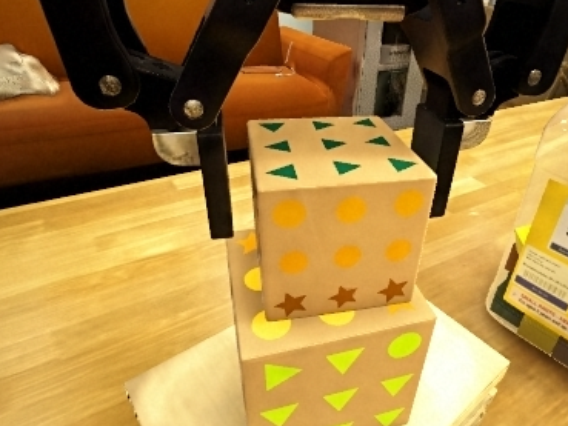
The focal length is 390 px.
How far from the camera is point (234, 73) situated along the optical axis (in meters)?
0.099

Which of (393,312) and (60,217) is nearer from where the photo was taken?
(393,312)

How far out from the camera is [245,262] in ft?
0.535

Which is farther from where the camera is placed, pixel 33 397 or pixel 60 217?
pixel 60 217

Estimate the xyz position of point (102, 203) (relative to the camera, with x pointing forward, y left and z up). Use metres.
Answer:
(0.452, 0.191, 0.010)

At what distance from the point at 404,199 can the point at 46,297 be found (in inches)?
12.53

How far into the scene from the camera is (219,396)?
0.190m

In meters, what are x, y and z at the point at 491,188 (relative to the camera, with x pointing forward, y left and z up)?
(0.465, -0.263, 0.031)

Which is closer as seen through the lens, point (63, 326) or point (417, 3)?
point (417, 3)

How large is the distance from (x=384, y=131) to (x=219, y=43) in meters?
0.071

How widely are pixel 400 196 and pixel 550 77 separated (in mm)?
59

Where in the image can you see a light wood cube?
(319, 376)

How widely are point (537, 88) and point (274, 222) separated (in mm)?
90

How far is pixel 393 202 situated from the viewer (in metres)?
0.115

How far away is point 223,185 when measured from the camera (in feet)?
0.393

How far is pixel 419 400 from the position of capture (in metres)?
0.181

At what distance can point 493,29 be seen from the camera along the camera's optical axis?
0.401 ft

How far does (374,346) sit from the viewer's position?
136 mm
